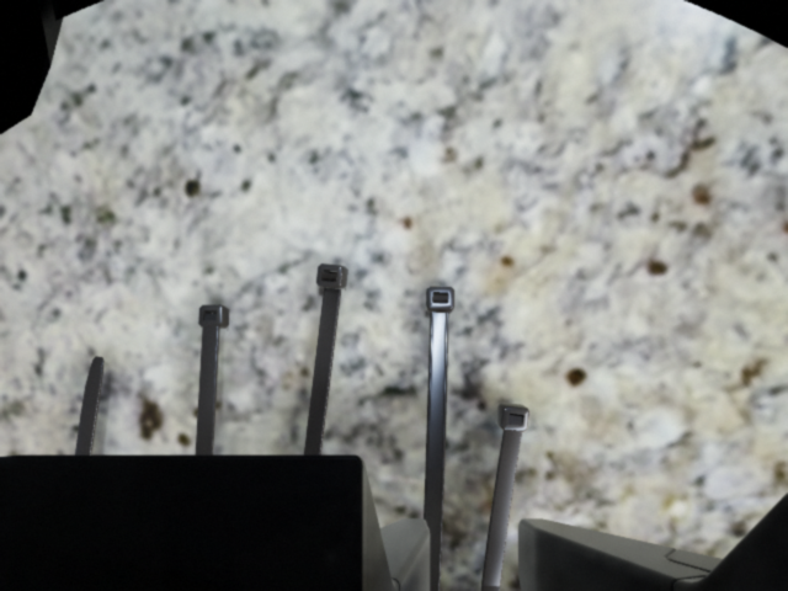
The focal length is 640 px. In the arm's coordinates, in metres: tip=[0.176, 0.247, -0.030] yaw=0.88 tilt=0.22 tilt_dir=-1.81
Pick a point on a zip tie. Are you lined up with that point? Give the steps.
Zip tie: at (437, 383)
Going straight down, the gripper lands at: (488, 453)
Gap right in the picture ≈ -0.013 m
Gap up in the picture ≈ 0.019 m
Picture right, in the arm's axes = (cos(yaw), sin(yaw)) = (cos(0.88), sin(0.88)) = (0.637, 0.771)
Picture up, in the arm's axes = (-sin(yaw), cos(yaw)) = (-0.771, 0.637)
Move = gap right * picture right + gap up * picture up = -0.013 * (0.637, 0.771) + 0.019 * (-0.771, 0.637) = (-0.023, 0.002) m
Goal = tip + move = (0.176, 0.247) + (-0.023, 0.002) = (0.153, 0.249) m
Length of the move = sqrt((-0.023)^2 + 0.002^2) = 0.023 m
Lined up (within 0.02 m)? 0.023 >= 0.02, so no
